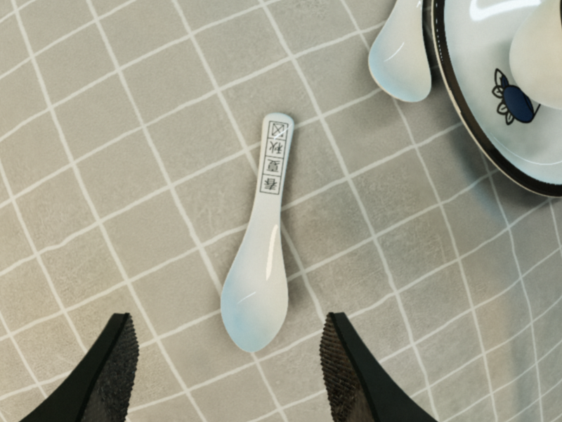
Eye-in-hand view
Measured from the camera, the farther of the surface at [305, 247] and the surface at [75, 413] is the surface at [305, 247].
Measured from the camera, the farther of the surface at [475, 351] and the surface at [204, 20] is the surface at [475, 351].
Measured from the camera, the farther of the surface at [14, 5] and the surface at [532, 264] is the surface at [532, 264].
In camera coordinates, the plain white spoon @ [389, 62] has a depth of 228 mm.
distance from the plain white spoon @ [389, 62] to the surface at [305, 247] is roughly 122 mm
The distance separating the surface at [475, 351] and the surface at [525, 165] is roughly 131 mm.
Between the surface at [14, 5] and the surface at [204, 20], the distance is 131 mm.
